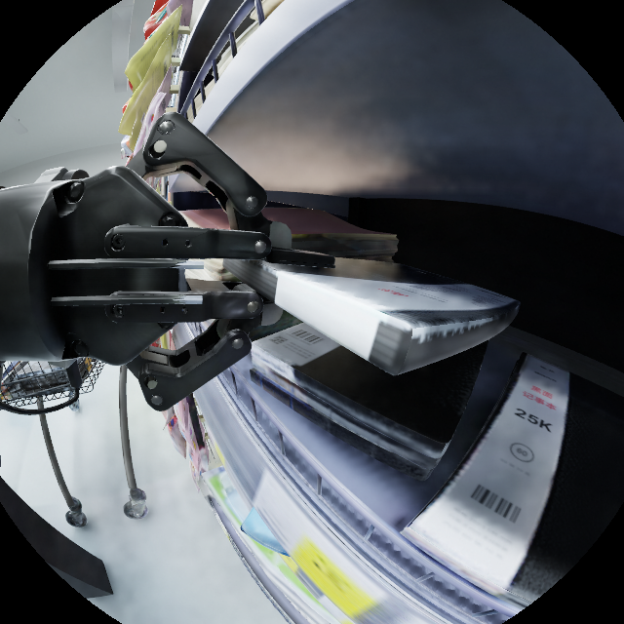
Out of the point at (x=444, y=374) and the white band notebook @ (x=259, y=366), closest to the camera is the point at (x=444, y=374).
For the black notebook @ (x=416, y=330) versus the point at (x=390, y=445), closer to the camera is the black notebook @ (x=416, y=330).
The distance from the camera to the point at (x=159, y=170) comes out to 7.6 cm.
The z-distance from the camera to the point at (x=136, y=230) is 7.0 cm.
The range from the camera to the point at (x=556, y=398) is 11.4 cm.
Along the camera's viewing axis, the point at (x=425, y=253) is 39.0 cm out.
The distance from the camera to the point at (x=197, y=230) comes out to 8.2 cm.
